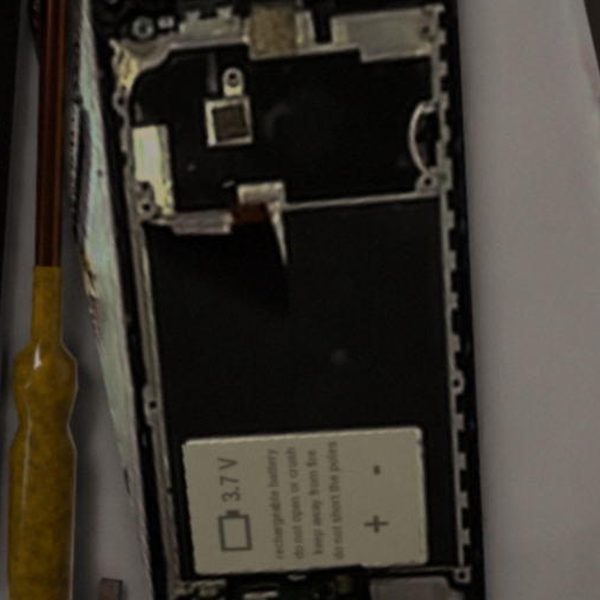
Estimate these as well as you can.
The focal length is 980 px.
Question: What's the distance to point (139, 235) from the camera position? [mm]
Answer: Approximately 219 mm

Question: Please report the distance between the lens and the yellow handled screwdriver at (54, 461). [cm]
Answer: Approximately 21.2 cm

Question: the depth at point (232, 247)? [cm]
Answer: Approximately 21.9 cm

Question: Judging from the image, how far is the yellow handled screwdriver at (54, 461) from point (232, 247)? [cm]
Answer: Approximately 6.2 cm

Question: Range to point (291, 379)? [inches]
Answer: Approximately 8.6 in

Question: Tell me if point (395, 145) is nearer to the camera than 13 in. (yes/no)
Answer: Yes

